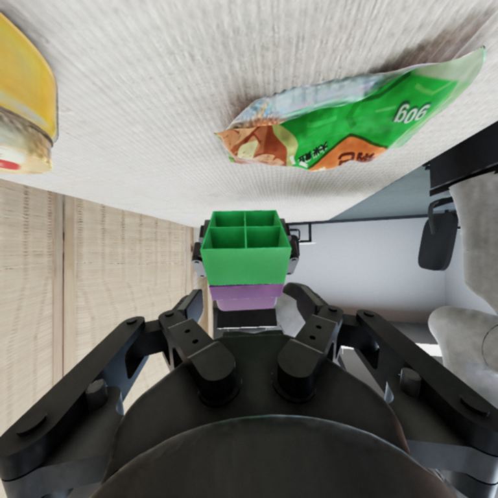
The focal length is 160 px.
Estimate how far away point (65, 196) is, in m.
0.590
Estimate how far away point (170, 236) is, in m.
0.847
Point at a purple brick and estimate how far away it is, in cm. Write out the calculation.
Location: (265, 295)
Endpoints: (212, 298), (281, 296)
Span in pixels = sqrt((281 - 212)^2 + (298 - 296)^2) = 69 px
Physical span ≈ 6.2 cm
Depth = focal length * physical span / span in pixels = 160 * 6.2 / 69 = 14.4 cm
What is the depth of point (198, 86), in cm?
13.2
